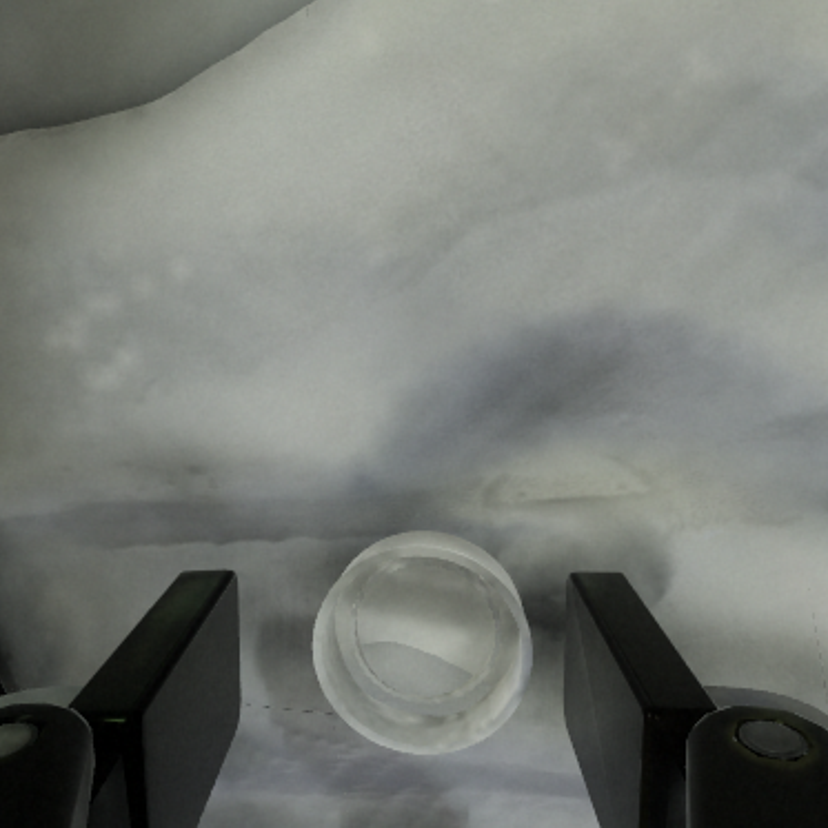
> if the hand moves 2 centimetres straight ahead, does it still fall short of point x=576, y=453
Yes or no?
No
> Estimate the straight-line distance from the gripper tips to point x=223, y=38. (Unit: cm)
approx 9 centimetres
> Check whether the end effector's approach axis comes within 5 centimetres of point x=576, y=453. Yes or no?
Yes
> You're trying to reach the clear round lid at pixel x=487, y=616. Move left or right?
For the clear round lid at pixel x=487, y=616, it's right.
